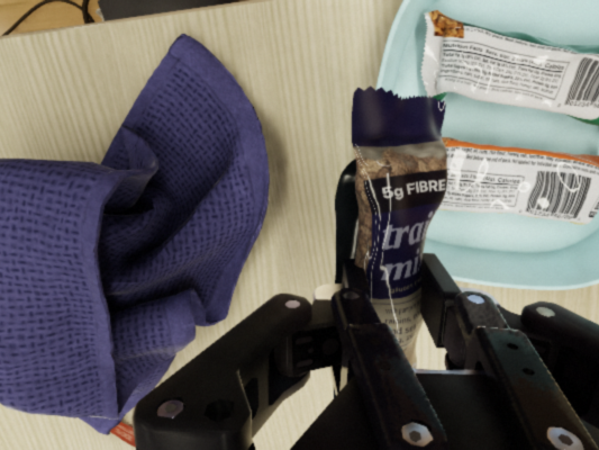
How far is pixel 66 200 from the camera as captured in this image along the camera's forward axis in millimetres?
175

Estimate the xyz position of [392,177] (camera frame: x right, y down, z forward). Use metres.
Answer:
(0.032, -0.016, 0.136)

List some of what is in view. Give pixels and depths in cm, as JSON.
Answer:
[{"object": "white snack bar", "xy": [481, 64], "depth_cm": 20.3}, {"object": "purple-blue cloth", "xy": [163, 246], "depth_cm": 23.2}]

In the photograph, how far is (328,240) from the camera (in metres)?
0.269

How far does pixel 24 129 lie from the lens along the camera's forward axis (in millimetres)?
255

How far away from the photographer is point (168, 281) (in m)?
0.253

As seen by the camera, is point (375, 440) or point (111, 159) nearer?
point (375, 440)

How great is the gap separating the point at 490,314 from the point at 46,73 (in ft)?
0.894

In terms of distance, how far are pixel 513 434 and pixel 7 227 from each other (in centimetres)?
20.6

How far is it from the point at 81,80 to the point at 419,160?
21.3 cm

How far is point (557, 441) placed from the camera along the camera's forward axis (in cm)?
6.7

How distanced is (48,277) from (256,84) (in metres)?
0.152

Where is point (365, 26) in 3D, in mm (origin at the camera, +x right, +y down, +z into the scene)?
(38, -114, 227)

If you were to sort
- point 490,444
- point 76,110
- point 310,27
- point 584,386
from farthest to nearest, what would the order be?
1. point 76,110
2. point 310,27
3. point 584,386
4. point 490,444

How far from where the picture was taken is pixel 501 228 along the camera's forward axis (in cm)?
25.7

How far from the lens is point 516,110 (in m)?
0.233

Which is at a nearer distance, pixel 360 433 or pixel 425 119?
pixel 360 433

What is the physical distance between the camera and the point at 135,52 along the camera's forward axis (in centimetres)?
23.7
